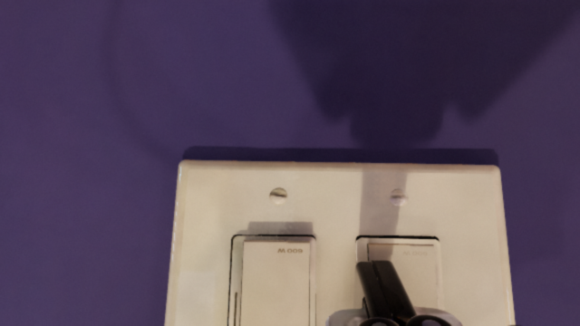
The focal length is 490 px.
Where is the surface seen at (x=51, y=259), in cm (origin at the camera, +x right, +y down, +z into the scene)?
(-9.0, 3.6, 18.4)

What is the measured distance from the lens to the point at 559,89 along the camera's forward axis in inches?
8.17

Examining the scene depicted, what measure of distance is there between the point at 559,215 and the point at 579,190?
0.045 feet

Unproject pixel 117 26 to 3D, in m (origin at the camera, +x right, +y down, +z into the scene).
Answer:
(-0.075, -0.060, 0.213)

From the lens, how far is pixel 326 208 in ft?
0.61

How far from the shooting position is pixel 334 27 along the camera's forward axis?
0.21 m

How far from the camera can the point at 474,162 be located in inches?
7.78

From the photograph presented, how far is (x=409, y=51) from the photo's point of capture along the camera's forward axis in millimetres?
211

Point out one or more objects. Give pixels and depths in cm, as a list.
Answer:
- light switch (261,295): 17.3 cm

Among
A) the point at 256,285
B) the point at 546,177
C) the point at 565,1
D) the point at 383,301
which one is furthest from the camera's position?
the point at 565,1

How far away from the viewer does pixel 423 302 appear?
174 millimetres

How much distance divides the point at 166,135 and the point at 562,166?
0.16 meters

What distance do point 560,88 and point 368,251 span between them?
111 millimetres

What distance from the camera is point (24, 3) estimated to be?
0.21m

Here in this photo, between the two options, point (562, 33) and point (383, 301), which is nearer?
point (383, 301)

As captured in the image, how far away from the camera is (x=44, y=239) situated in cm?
18.6

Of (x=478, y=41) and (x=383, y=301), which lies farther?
(x=478, y=41)

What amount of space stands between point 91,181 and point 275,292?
3.35 inches
